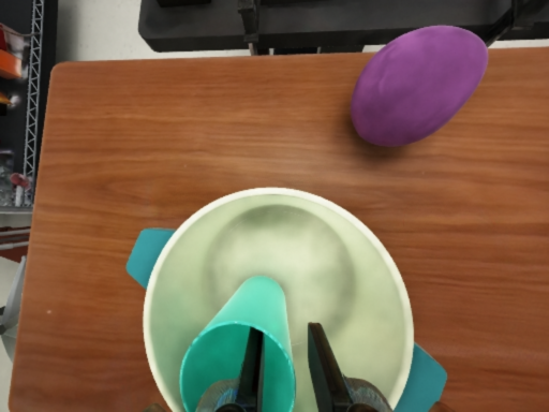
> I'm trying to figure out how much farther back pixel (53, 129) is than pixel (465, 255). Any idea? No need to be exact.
4 centimeters
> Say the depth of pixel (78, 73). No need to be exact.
16 centimeters
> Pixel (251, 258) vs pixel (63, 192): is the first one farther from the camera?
Nope
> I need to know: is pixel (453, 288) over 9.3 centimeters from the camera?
Yep
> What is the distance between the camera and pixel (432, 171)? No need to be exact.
13 centimeters
